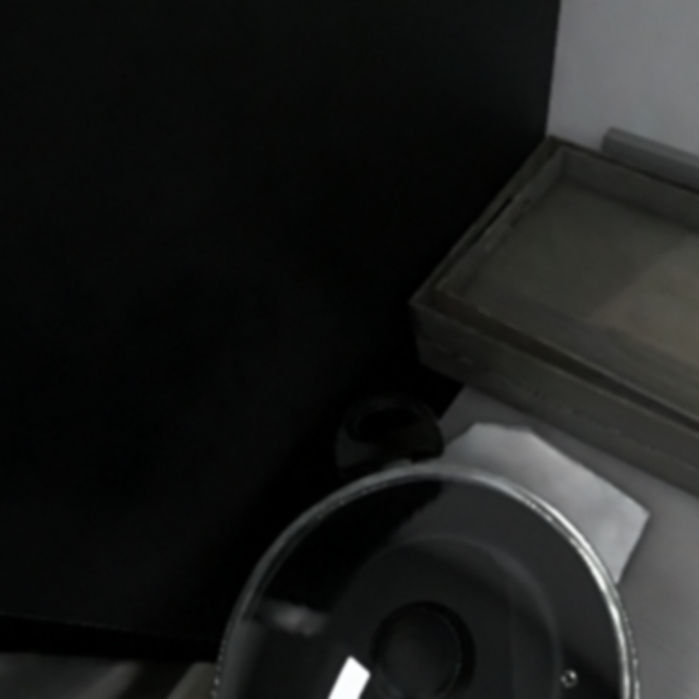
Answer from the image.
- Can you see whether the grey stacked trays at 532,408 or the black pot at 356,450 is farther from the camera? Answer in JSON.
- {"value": "grey stacked trays"}
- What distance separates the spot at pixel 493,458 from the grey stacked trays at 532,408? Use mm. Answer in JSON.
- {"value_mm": 65}
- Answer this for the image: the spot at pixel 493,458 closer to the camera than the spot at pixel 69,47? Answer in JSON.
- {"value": false}
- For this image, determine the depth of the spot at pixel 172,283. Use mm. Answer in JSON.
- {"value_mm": 292}
